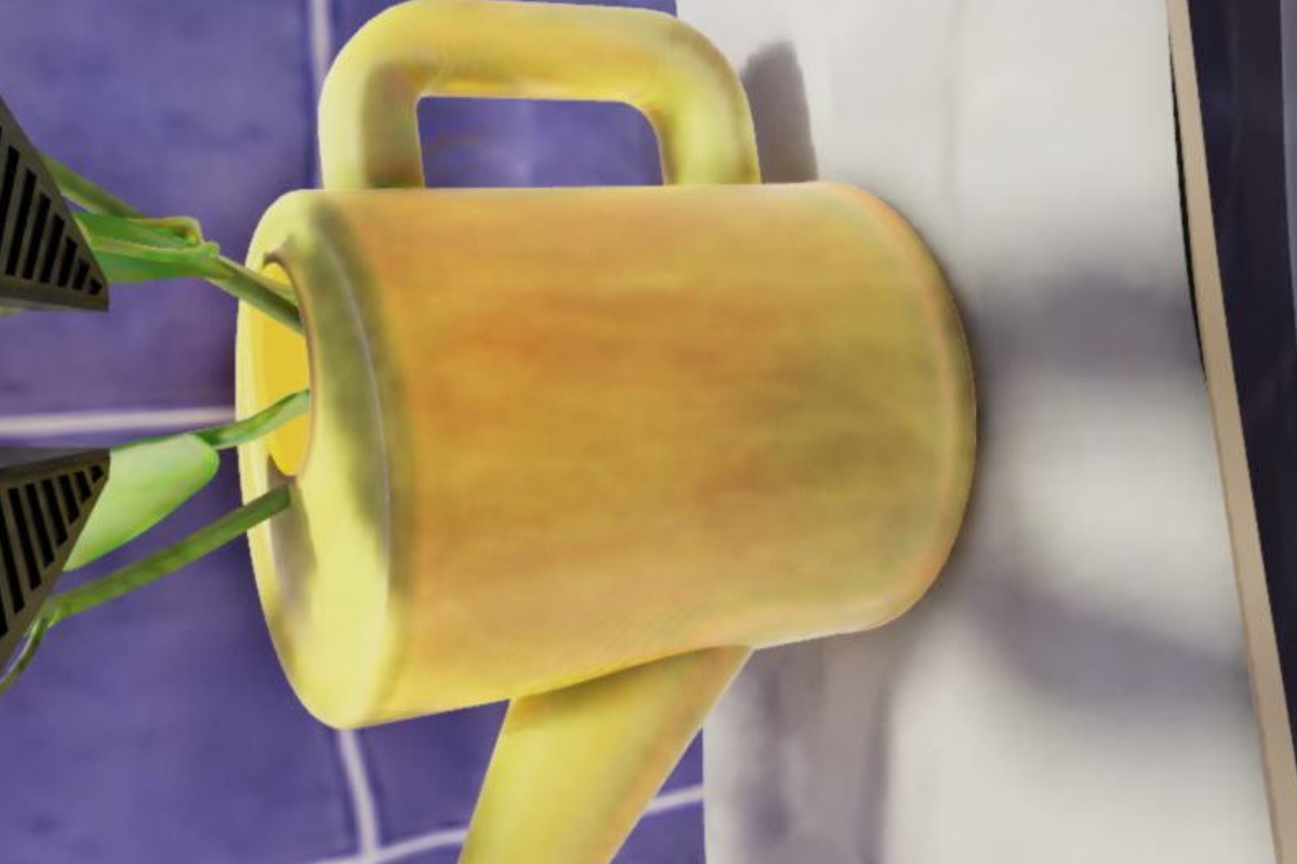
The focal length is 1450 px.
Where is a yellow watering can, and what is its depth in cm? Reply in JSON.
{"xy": [552, 524], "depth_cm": 23.3}
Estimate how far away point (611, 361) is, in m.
0.238
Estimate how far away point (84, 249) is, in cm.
19.5
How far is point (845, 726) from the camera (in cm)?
31.5
